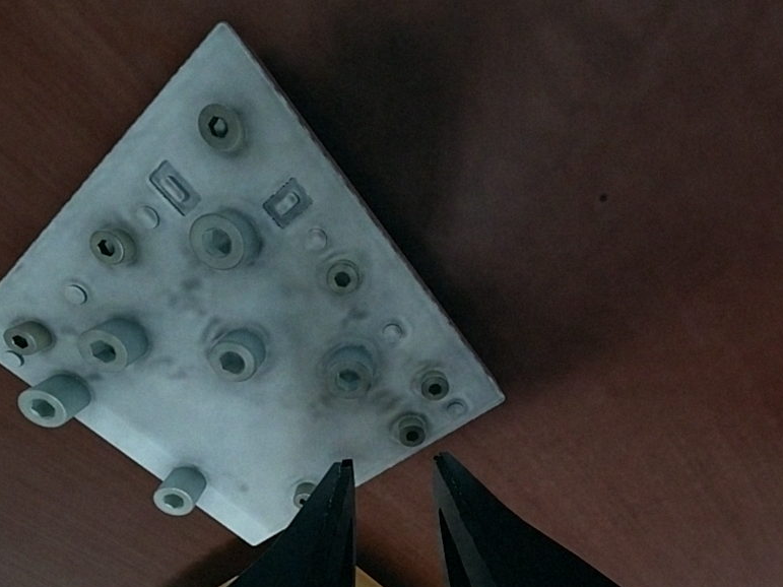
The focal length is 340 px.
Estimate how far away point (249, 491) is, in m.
0.12
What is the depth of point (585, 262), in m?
0.12
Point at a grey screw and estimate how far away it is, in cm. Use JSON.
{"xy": [118, 251], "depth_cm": 8.0}
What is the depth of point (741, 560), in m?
0.19
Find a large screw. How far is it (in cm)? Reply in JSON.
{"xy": [344, 374], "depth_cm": 9.4}
